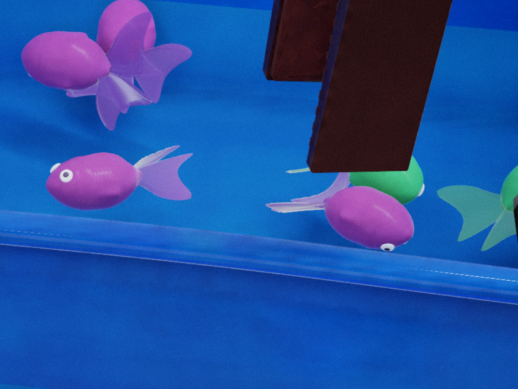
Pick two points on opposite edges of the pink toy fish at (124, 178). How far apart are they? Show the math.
Actual span: about 3.5 cm
Edges: (45, 186), (177, 174)
Span in pixels = sqrt((177 - 45)^2 + (186 - 174)^2) = 133 px
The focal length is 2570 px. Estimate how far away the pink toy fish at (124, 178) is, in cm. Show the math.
Distance from the camera = focal length * actual span / span in pixels = 2570 * 3.5 / 133 = 67.6 cm
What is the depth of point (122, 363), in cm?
60.9
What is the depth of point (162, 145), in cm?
74.6
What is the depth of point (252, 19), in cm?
75.1
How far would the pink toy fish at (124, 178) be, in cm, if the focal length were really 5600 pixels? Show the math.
Distance from the camera = focal length * actual span / span in pixels = 5600 * 3.5 / 133 = 147.4 cm
